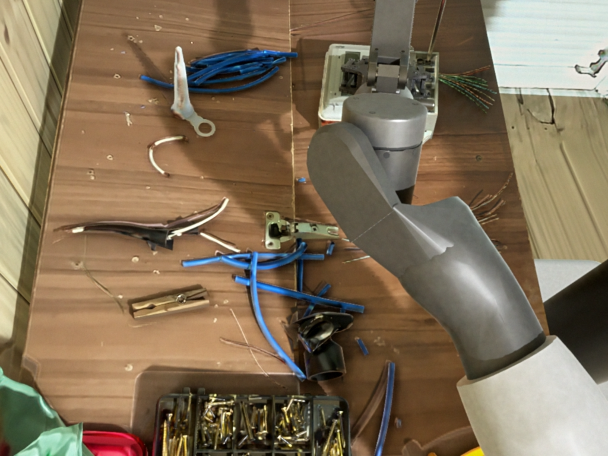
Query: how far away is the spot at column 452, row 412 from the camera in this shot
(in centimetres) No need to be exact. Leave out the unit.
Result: 58
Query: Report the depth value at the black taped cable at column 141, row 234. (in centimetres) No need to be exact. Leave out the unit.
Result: 62
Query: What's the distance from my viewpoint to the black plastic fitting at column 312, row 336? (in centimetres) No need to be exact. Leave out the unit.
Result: 59
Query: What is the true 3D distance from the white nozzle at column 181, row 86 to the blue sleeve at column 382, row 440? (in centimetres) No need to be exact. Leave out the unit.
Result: 40
